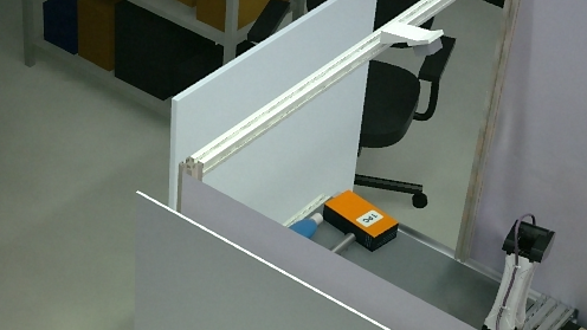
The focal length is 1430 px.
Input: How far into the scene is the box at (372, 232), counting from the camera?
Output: 3.68 metres
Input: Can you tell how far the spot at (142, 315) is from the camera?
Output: 2.43 metres
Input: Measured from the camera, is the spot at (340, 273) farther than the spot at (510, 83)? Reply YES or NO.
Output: NO
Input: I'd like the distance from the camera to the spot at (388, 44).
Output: 2.77 metres
